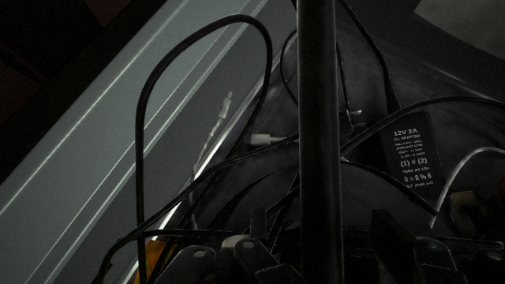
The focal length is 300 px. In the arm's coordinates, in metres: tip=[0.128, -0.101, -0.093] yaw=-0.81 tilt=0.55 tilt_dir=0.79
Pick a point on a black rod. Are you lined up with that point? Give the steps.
Black rod: at (312, 117)
Going straight down, the gripper lands at: (312, 221)
Error right in the image ≈ 0.002 m
Error up in the image ≈ 0.059 m
Image right, in the arm's axes = (cos(yaw), sin(yaw)) = (cos(-0.81), sin(-0.81)) = (0.689, -0.724)
Image up, in the arm's axes = (-sin(yaw), cos(yaw)) = (0.724, 0.689)
Move = error right * image right + error up * image up = 0.002 * (0.689, -0.724) + 0.059 * (0.724, 0.689) = (0.044, 0.039) m
Target = tip + move = (0.128, -0.101) + (0.044, 0.039) = (0.172, -0.062) m
Distance to move = sqrt(0.044^2 + 0.039^2) = 0.059 m
Lined up (within 0.02 m)? 0.059 >= 0.02, so no
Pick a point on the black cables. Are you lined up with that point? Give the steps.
Black cables: at (407, 134)
Going straight down, the gripper lands at: (312, 221)
Error right in the image ≈ 0.103 m
Error up in the image ≈ 0.085 m
Image right, in the arm's axes = (cos(yaw), sin(yaw)) = (cos(-0.81), sin(-0.81)) = (0.689, -0.724)
Image up, in the arm's axes = (-sin(yaw), cos(yaw)) = (0.724, 0.689)
Move = error right * image right + error up * image up = 0.103 * (0.689, -0.724) + 0.085 * (0.724, 0.689) = (0.133, -0.016) m
Target = tip + move = (0.128, -0.101) + (0.133, -0.016) = (0.261, -0.117) m
Distance to move = sqrt(0.133^2 + (-0.016)^2) = 0.134 m
Lined up (within 0.02 m)? 0.134 >= 0.02, so no
